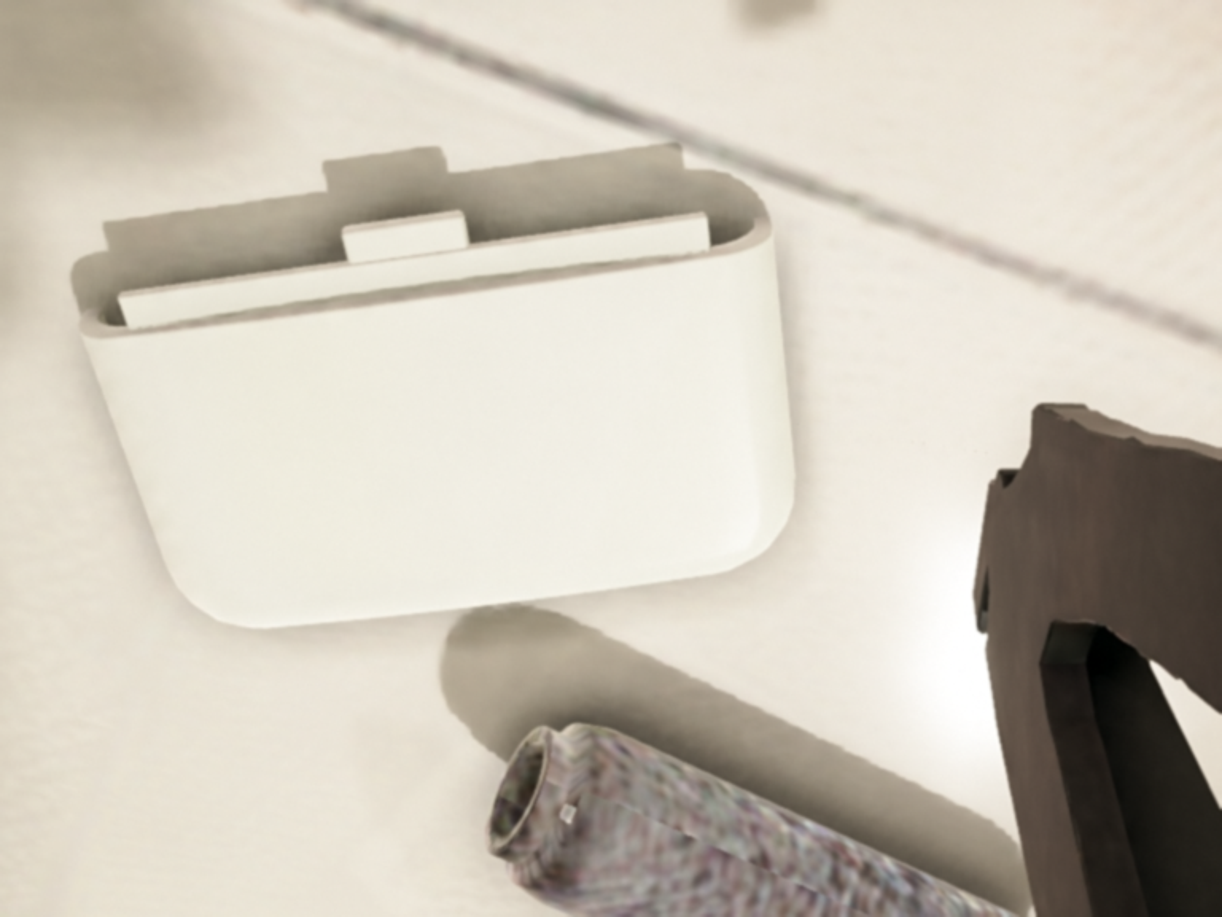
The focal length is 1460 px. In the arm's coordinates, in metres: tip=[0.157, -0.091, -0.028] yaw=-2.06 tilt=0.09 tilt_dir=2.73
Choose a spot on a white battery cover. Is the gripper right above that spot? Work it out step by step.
White battery cover: at (326, 386)
Where the gripper would land: (449, 335)
Offset right in the image: about -0.010 m
Offset up in the image: about -0.004 m
Image right, in the arm's axes = (cos(yaw), sin(yaw)) = (cos(-2.06), sin(-2.06)) = (-0.470, -0.883)
Image up, in the arm's axes = (-sin(yaw), cos(yaw)) = (0.883, -0.470)
Move = offset right * image right + offset up * image up = -0.010 * (-0.470, -0.883) + (-0.004) * (0.883, -0.470) = (0.001, 0.011) m
Target = tip + move = (0.157, -0.091) + (0.001, 0.011) = (0.158, -0.080) m
Length of the move = sqrt(0.001^2 + 0.011^2) = 0.011 m
Lined up (within 0.02 m)? 0.011 < 0.02, so yes
